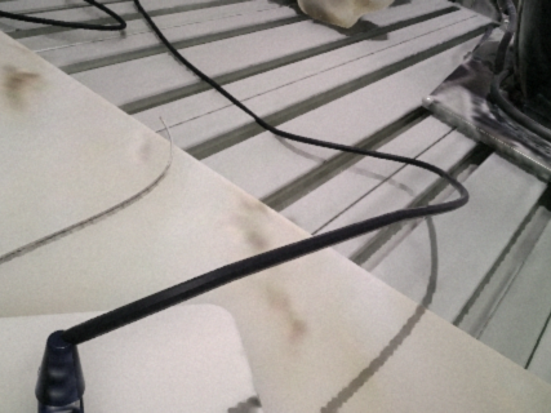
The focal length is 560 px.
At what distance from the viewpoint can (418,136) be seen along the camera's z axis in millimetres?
318

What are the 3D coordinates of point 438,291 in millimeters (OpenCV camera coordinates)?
(62, 32, 214)

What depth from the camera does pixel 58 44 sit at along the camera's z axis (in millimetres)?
302

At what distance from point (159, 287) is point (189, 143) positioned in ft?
0.313

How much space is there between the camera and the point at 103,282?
0.565 feet

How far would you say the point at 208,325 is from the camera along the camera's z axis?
5.17 inches

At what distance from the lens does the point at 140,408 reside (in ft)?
0.364

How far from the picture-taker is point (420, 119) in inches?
14.52

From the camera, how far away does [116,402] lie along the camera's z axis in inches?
4.36

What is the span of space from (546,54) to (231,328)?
30.2cm

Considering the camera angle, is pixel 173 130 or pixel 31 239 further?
pixel 173 130

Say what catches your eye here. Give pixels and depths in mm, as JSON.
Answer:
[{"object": "dark cable connector", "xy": [66, 394], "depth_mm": 88}]

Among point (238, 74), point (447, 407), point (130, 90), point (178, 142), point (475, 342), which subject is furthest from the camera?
point (238, 74)

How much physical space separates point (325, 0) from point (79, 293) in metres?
0.329

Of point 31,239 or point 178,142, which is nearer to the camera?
point 31,239

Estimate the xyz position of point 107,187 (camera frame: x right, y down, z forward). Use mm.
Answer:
(-63, -7, 209)

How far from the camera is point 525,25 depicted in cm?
37.4

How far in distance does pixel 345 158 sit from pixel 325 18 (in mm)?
179
